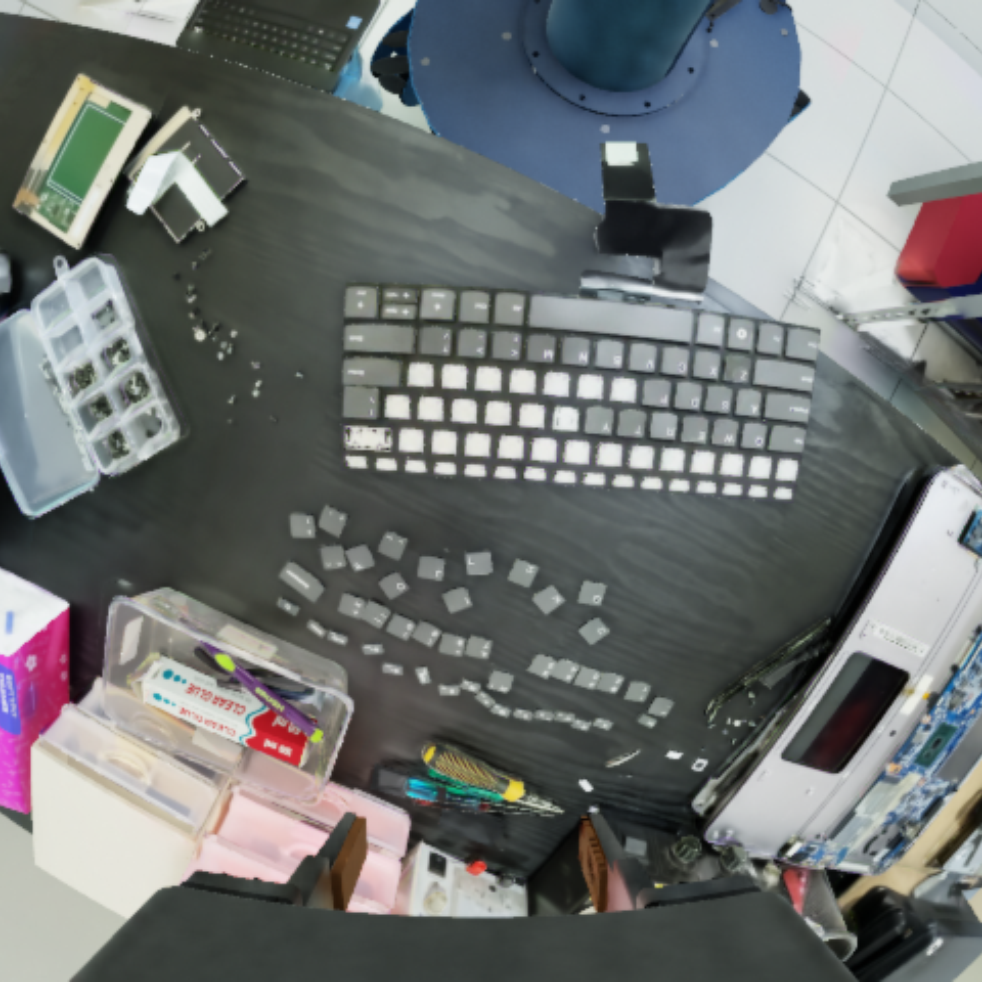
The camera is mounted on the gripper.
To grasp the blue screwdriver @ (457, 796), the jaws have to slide left.
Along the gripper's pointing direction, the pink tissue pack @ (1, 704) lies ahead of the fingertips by 153 millimeters.
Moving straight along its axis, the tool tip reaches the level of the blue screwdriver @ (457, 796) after 248 millimeters.
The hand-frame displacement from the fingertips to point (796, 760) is 241 millimeters to the right, 75 millimeters down and 230 millimeters forward.
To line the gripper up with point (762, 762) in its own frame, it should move 206 millimeters to the right and 69 millimeters down.
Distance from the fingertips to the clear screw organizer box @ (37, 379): 374 millimeters.
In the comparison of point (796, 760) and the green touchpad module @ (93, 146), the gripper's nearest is point (796, 760).
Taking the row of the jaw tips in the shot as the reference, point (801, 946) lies below it.
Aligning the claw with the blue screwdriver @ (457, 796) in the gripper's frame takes 16 millimeters to the left and 93 millimeters down.
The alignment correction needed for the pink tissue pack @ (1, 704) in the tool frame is 335 millimeters to the left and 27 millimeters down.
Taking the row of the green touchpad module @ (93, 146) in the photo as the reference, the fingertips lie below it.
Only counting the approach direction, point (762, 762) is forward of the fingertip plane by 220 millimeters.
